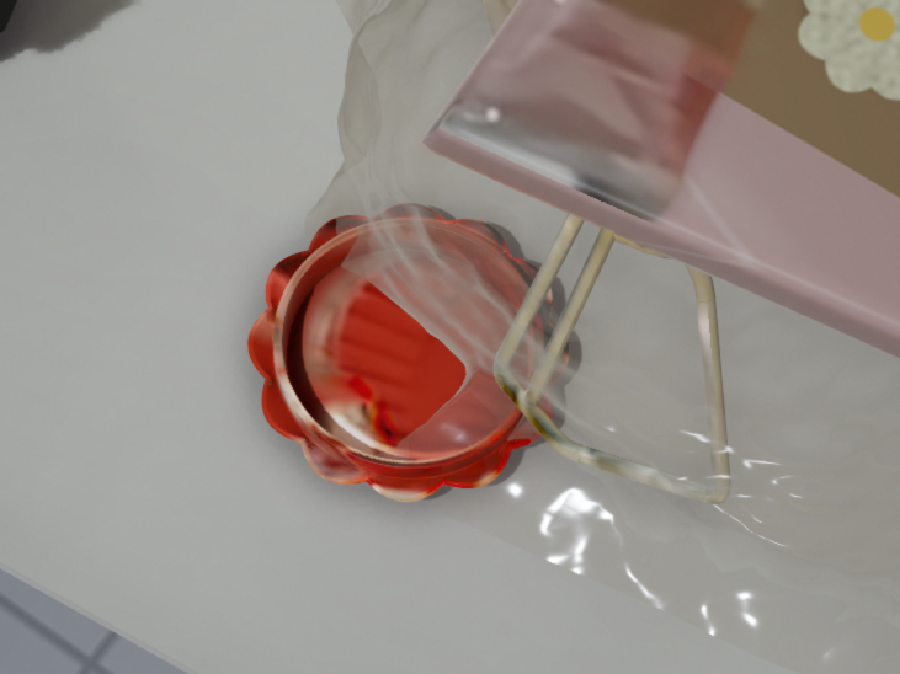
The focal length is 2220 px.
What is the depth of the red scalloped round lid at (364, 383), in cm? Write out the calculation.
Actual size ≈ 7.8 cm
Opposite edges: (267, 276), (458, 488)
Size in pixels = √((458 − 267)² + (488 − 276)²) = 285 px
Distance from the camera = focal length × actual size ÷ size in pixels = 2220 × 7.8 ÷ 285 = 60.8 cm
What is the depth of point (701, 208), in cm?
46.5
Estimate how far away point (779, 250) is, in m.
0.461
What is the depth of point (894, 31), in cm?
47.9
